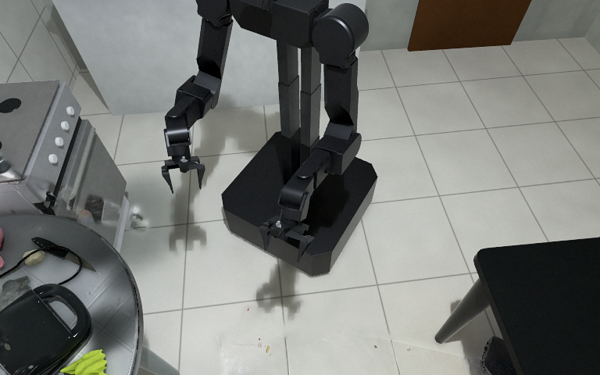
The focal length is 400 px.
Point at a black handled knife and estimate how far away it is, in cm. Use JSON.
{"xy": [68, 255], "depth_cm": 120.2}
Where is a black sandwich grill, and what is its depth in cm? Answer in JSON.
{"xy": [22, 336], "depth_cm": 98.4}
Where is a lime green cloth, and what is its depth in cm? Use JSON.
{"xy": [84, 365], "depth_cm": 99.2}
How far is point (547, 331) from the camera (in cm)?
106.6
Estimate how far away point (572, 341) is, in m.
1.05
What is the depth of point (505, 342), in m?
1.08
